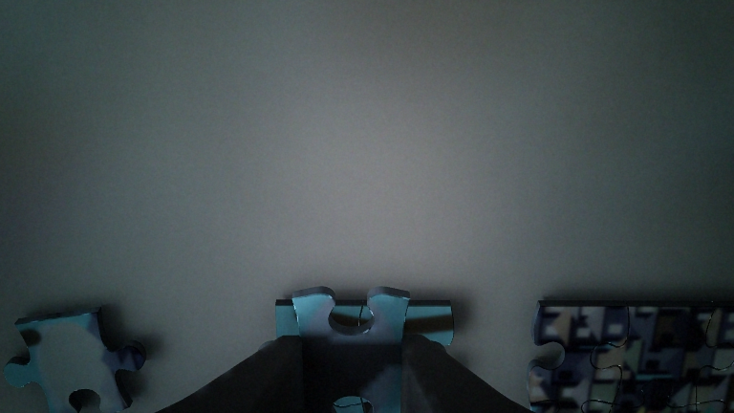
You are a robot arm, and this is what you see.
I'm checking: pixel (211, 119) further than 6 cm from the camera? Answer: Yes.
